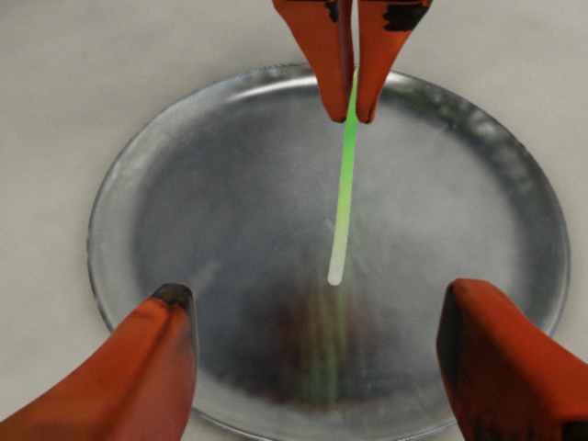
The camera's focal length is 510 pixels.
[request] How far into the scene is pixel (44,310), counting from the camera?
A. 31.7 inches
B. 10.5 inches
C. 18.3 inches
[reply] B.
[request] Pick the farther one: the long thin green stalk at (351,114) or pixel (356,54).
A. pixel (356,54)
B. the long thin green stalk at (351,114)
[reply] A.
[request] Camera distance of pixel (493,143)?
A. 13.0 inches
B. 3.3 inches
C. 8.2 inches
D. 5.2 inches
[reply] A.
[request] From the camera, how far is pixel (445,180)?
A. 17.8 inches
B. 12.6 inches
[reply] B.
